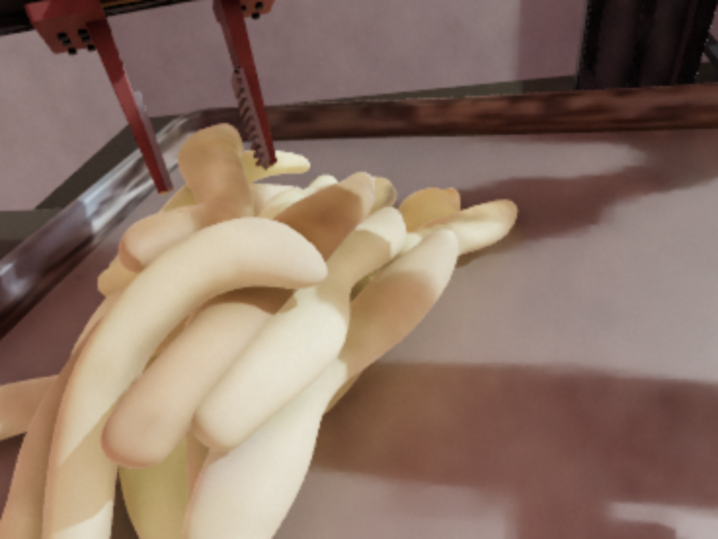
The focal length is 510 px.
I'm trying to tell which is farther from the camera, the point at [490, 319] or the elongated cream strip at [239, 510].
The point at [490, 319].

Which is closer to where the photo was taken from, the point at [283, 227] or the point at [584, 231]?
The point at [283, 227].

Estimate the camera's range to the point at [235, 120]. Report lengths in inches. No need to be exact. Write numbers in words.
Eighteen inches.

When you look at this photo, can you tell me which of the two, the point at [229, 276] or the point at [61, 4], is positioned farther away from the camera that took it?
The point at [61, 4].

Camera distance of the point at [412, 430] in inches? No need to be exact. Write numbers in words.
Eight inches.

